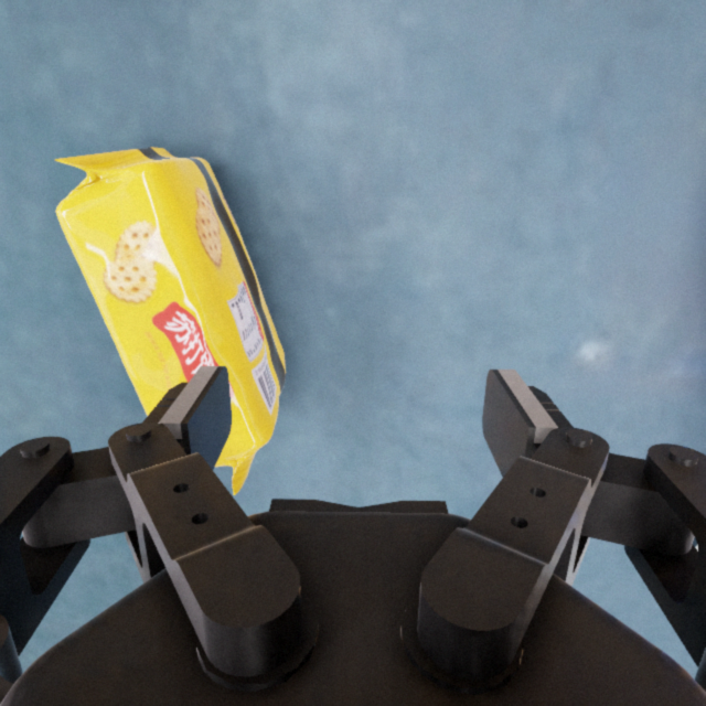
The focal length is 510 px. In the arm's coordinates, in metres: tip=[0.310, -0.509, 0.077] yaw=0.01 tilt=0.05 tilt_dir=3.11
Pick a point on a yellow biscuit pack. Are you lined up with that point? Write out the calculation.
Yellow biscuit pack: pixel (120, 230)
Going straight down, the gripper lands at: (369, 284)
Offset right in the image: about -0.092 m
Offset up in the image: about 0.041 m
Image right, in the arm's axes = (cos(yaw), sin(yaw)) = (cos(0.01), sin(0.01)) = (1.000, 0.010)
Image up, in the arm's axes = (-sin(yaw), cos(yaw)) = (-0.010, 1.000)
Move = offset right * image right + offset up * image up = -0.092 * (1.000, 0.010) + 0.041 * (-0.010, 1.000) = (-0.092, 0.040) m
Target = tip + move = (0.310, -0.509) + (-0.092, 0.040) = (0.218, -0.469) m
Length of the move = sqrt((-0.092)^2 + 0.040^2) = 0.100 m
Lined up (within 0.02 m)? 0.100 >= 0.02, so no
